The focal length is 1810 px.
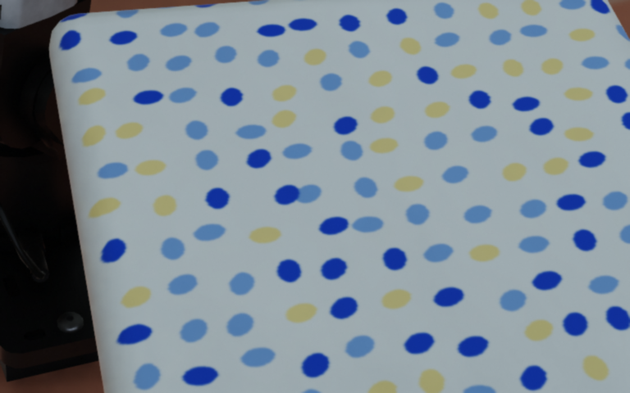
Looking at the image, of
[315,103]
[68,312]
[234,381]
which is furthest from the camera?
[68,312]

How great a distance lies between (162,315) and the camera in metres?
0.563

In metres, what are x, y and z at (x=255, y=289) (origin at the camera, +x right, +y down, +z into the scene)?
(-0.019, 0.030, 0.574)

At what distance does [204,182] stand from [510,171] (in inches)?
4.17

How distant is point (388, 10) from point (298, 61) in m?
0.049

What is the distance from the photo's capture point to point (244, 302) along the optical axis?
56.9 cm

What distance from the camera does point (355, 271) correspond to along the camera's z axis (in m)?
0.583

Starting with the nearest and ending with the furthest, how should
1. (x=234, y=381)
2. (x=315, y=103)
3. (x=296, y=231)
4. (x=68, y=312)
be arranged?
(x=234, y=381) → (x=296, y=231) → (x=315, y=103) → (x=68, y=312)

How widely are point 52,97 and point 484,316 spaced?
300 mm

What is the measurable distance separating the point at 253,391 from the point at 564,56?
209mm

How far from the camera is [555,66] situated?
0.672 m

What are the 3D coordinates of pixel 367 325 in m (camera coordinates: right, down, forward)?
(0.016, 0.040, 0.565)

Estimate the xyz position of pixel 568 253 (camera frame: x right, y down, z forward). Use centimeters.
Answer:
(8.4, 1.9, 59.6)

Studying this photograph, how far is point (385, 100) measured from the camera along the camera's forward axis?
65.1 centimetres

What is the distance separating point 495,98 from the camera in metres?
0.656

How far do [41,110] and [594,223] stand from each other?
29.6 centimetres

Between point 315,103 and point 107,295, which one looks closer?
point 107,295

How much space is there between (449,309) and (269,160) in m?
0.090

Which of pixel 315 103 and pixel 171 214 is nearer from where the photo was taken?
pixel 171 214

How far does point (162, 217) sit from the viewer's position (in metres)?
0.597

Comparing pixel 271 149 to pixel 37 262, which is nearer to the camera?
pixel 271 149

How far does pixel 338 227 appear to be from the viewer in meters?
0.598

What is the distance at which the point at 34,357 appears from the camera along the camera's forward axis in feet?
2.763
